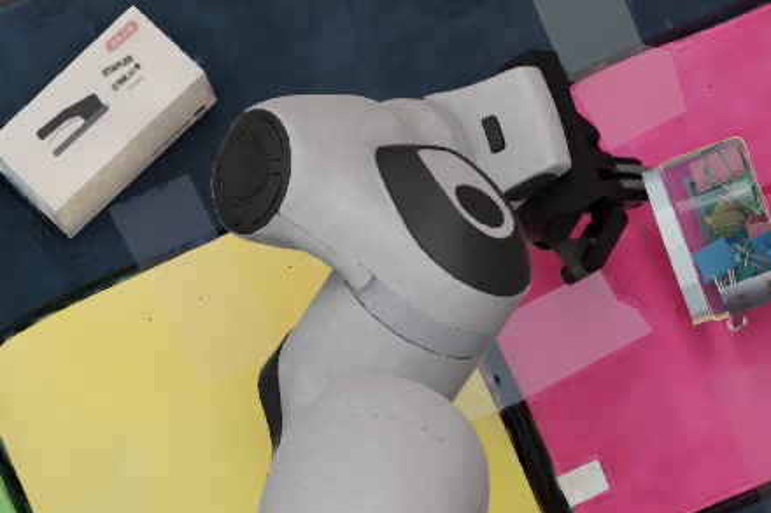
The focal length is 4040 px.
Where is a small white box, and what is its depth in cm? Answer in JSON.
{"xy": [121, 121], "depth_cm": 248.7}
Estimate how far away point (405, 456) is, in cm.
192.6
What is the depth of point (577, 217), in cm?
237.5
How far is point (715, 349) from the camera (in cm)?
248.9
